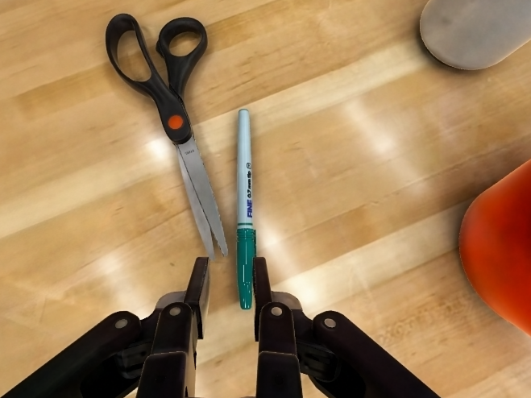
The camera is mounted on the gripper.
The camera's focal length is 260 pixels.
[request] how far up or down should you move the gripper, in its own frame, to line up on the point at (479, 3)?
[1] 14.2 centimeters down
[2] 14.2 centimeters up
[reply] 2
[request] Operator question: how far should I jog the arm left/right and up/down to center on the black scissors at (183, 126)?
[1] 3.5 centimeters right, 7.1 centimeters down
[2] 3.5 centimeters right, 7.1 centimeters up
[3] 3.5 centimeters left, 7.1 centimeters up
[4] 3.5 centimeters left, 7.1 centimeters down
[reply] 3
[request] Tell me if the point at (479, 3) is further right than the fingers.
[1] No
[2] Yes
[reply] 2
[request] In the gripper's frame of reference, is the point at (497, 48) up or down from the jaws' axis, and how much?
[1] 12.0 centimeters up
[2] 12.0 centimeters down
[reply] 1
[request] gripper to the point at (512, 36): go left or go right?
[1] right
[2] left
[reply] 1
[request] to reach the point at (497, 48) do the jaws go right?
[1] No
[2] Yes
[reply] 2
